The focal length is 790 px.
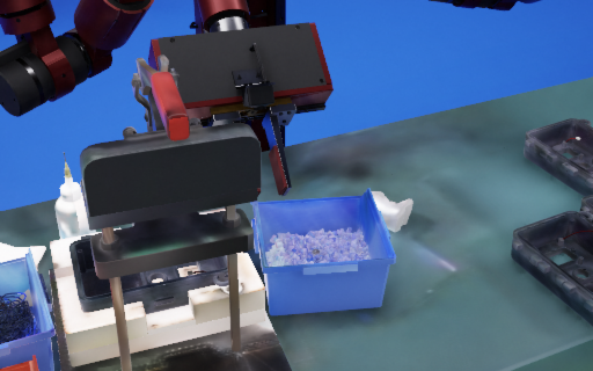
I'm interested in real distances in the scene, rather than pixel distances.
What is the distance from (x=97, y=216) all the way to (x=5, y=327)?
256 millimetres

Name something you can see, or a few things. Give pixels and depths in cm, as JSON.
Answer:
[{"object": "black press", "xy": [178, 182], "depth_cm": 55.2}]

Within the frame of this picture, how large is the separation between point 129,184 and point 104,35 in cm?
44.7

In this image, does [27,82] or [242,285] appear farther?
[27,82]

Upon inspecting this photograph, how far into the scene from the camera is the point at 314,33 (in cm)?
76.5

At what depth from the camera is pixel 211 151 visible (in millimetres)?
547

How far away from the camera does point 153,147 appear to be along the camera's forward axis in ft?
1.748

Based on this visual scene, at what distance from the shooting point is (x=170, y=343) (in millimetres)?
709

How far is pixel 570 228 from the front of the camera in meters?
0.867

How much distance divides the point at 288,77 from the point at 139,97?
0.661ft

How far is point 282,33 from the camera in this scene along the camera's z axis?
757 millimetres

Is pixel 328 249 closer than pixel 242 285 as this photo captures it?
No

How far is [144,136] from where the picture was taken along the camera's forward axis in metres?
0.554

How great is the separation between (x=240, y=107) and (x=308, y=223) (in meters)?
0.190

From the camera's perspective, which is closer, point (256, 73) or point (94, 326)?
point (94, 326)

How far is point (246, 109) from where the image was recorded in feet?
2.380

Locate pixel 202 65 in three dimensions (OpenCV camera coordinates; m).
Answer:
(-0.086, -0.110, 0.725)

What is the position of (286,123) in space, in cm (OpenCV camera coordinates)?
(-0.9, -6.0, 76.4)
